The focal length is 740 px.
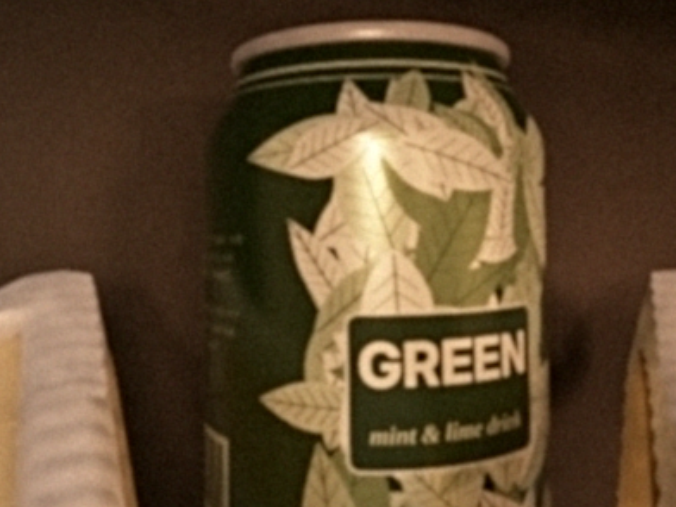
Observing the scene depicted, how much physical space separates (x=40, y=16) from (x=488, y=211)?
124 millimetres

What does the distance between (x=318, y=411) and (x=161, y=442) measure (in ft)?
0.26

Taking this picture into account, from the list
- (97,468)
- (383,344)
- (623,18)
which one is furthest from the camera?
(623,18)

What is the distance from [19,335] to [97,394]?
3.4cm

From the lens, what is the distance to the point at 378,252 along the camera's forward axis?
0.373 ft

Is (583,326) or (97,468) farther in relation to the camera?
(583,326)

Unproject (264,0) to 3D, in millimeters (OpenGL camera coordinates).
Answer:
(-18, 62, -177)

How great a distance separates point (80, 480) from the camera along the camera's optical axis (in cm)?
8.7

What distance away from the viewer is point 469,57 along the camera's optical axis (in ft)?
0.41

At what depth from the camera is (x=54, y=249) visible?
0.588 feet

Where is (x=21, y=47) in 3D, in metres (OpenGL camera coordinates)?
(-0.078, 0.051, -0.177)

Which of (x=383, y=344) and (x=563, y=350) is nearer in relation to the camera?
(x=383, y=344)

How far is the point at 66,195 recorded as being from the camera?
0.18m

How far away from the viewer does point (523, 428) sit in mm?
125

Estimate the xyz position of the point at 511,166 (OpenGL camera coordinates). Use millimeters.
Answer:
(29, 15, -121)

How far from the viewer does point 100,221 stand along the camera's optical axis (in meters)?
0.18

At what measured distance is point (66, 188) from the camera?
0.18 metres

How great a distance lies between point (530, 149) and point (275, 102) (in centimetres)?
4.5

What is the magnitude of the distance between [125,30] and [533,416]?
129 millimetres

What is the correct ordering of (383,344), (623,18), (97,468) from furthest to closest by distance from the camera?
(623,18)
(383,344)
(97,468)

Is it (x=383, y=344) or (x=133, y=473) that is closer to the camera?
(x=383, y=344)

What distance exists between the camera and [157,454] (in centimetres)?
18.2

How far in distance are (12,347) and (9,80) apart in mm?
81
